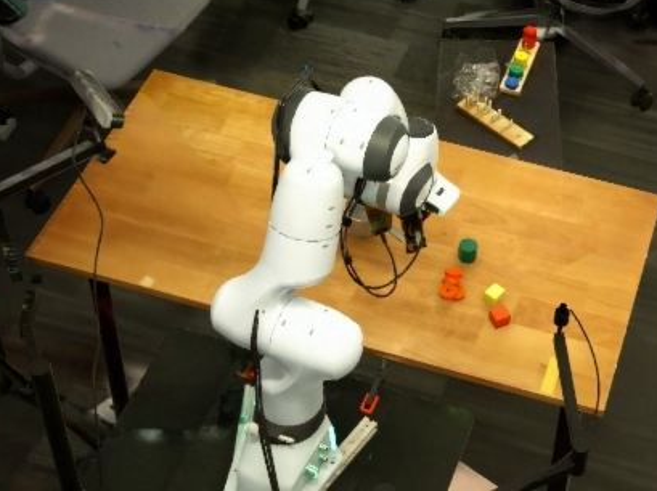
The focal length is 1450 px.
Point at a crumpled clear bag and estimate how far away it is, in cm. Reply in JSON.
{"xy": [471, 77], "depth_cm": 370.1}
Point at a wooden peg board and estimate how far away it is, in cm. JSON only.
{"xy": [498, 125], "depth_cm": 362.3}
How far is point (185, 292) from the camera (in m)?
2.89
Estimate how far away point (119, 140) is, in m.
3.18
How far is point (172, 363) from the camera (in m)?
2.70
